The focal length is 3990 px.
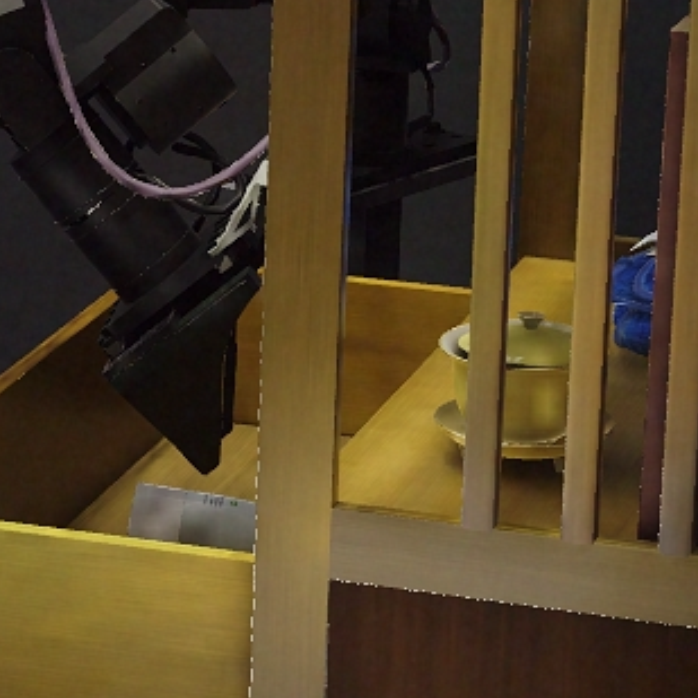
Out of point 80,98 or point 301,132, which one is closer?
point 301,132

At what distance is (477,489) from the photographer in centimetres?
194.7

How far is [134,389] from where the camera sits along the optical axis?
2231 mm

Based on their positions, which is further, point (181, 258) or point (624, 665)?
point (181, 258)

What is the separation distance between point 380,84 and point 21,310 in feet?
2.704

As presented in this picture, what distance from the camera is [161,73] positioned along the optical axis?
2235 millimetres

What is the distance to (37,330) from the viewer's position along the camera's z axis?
341.2 cm

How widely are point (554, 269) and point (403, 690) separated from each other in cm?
54.8

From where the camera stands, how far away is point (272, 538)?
6.510ft

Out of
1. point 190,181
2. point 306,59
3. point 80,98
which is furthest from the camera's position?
point 190,181

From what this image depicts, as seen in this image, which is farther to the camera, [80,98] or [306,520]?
[80,98]

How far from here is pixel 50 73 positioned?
2.204m

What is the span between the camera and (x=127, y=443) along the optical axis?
2.463m

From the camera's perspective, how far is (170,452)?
8.222 ft

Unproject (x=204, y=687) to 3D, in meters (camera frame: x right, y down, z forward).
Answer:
(-0.074, 0.173, 2.035)

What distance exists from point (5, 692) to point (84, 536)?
9.7cm

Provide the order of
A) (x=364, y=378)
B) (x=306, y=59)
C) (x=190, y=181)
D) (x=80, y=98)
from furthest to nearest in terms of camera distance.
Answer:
(x=190, y=181)
(x=364, y=378)
(x=80, y=98)
(x=306, y=59)

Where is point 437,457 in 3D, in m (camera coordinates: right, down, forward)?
(0.047, 0.057, 2.108)

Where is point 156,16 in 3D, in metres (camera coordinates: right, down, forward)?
(-0.107, -0.185, 2.231)

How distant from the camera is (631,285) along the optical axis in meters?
2.324

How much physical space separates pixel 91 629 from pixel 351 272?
2.305 ft

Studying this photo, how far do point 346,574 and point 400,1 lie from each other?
0.739 meters

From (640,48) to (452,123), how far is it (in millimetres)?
173
